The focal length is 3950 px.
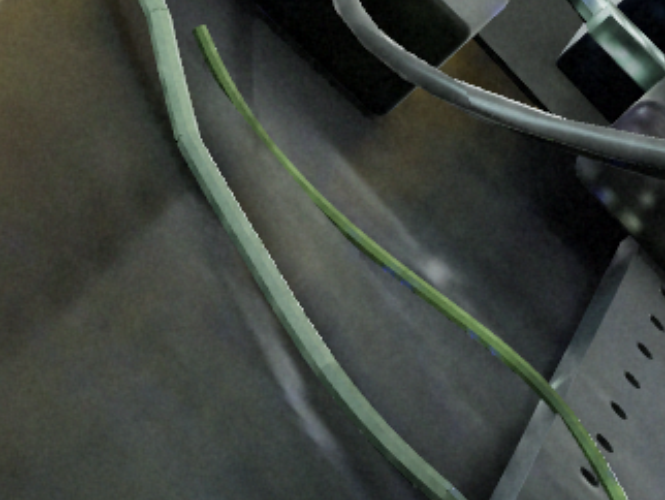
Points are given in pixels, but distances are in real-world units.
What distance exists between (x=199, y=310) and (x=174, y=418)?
0.166ft

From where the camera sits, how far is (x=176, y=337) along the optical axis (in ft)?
2.438

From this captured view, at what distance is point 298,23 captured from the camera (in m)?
0.924

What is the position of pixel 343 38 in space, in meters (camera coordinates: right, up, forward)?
(0.003, 0.050, 0.925)

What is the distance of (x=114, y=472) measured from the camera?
2.224 feet

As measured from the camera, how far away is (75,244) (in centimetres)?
73.7

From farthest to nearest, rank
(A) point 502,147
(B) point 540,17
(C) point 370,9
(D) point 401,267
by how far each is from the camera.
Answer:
1. (B) point 540,17
2. (A) point 502,147
3. (C) point 370,9
4. (D) point 401,267

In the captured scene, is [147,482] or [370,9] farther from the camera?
[370,9]

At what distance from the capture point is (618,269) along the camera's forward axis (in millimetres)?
979

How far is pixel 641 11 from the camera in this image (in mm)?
1087

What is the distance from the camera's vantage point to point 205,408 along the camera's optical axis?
2.394ft

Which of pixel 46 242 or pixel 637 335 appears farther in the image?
pixel 637 335

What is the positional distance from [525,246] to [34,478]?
325 mm

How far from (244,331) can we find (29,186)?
5.8 centimetres

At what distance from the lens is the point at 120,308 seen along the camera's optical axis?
0.732 metres

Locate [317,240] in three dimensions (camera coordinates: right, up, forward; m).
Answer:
(-0.003, 0.002, 0.844)

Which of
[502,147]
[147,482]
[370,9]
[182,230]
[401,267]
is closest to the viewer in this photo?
[147,482]

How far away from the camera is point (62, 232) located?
2.417 ft

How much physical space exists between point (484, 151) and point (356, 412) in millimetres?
241

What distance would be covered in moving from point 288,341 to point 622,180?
0.210 meters

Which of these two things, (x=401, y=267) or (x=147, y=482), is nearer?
(x=147, y=482)

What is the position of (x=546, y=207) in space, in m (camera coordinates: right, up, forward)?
(0.054, 0.011, 0.997)

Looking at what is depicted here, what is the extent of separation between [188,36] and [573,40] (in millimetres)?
259
